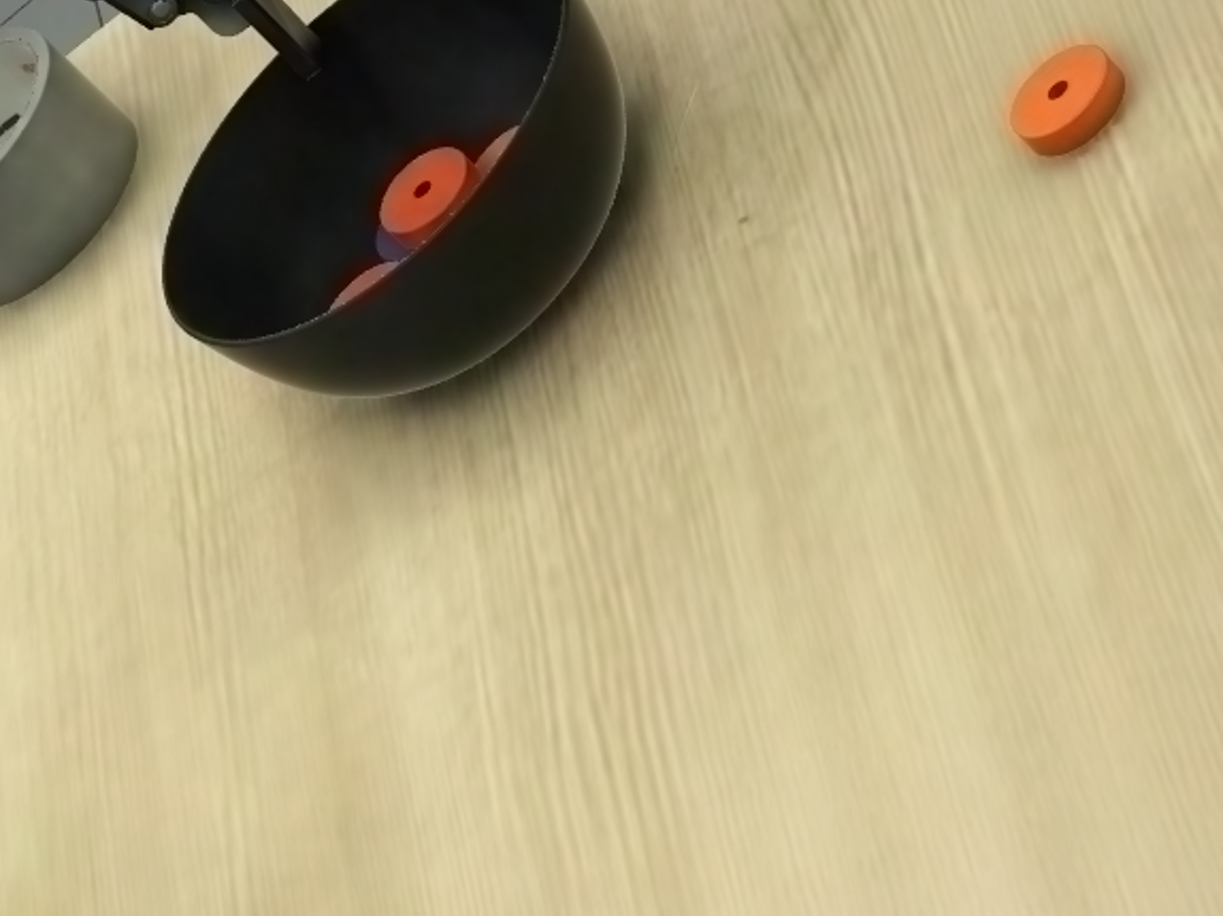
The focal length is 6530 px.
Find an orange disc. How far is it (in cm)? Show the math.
Pixel: (1066, 116)
Edges: (1025, 143), (1110, 57)
Apparent span = sqrt((1110 - 1025)^2 + (143 - 57)^2) = 121 px
Actual span: about 3.6 cm
Depth = focal length * actual span / apparent span = 6530 * 3.6 / 121 = 194.3 cm
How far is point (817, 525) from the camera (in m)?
1.93
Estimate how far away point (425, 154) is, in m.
2.17
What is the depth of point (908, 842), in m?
1.80
